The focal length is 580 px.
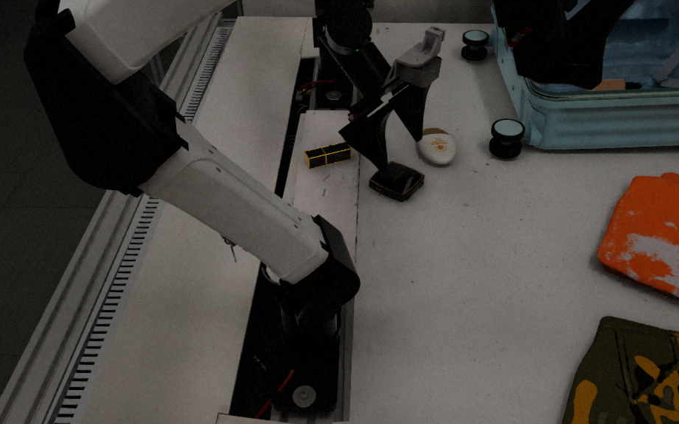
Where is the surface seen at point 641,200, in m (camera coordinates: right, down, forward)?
(0.445, -0.017, 0.842)

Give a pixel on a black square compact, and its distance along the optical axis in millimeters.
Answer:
(397, 183), 889 millimeters

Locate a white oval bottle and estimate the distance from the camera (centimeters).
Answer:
(443, 145), 95.3 centimeters

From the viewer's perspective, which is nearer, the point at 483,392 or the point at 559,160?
the point at 483,392

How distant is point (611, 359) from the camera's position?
0.654m

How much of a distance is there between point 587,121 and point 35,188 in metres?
1.923

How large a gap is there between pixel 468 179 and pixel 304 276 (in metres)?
0.438

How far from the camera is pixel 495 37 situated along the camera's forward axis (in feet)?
3.873

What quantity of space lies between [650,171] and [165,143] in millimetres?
806

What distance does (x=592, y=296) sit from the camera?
29.21 inches

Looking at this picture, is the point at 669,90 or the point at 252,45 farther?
the point at 252,45

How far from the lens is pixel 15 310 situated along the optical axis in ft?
5.612

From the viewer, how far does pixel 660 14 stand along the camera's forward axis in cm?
114.7

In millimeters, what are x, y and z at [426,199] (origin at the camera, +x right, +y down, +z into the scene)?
(135, -19, 889)

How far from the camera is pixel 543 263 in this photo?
0.787 metres

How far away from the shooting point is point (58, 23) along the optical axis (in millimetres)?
362

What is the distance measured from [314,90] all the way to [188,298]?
544 mm

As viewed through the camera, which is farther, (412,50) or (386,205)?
(386,205)

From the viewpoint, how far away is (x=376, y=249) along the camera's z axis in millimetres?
812
